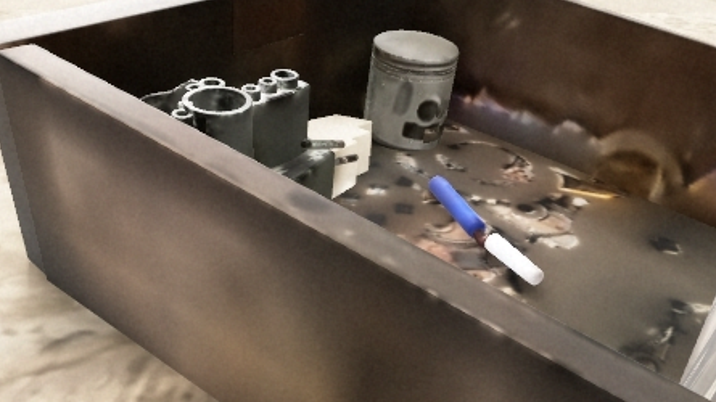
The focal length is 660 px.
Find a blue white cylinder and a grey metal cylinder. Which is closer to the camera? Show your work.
Blue white cylinder: at (504, 254), depth ≈ 30.8 cm
Grey metal cylinder: at (411, 90), depth ≈ 37.8 cm
Compare the depths: 30.8 < 37.8
Answer: blue white cylinder
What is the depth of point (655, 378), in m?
0.146
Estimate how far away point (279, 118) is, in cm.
26.2
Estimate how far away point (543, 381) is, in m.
0.150
